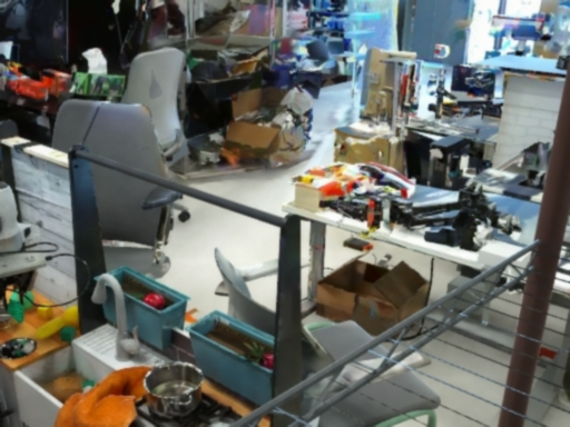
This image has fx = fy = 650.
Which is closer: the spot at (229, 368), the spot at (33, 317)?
the spot at (229, 368)
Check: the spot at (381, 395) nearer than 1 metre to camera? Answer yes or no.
no
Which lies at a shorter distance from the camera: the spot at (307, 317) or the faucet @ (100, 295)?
the faucet @ (100, 295)
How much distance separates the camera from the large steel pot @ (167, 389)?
1.48 metres
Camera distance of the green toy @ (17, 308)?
1.66 metres
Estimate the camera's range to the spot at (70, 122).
2.41 metres
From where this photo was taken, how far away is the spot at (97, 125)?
2.41 metres
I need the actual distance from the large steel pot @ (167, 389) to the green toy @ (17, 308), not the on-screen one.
0.48 metres
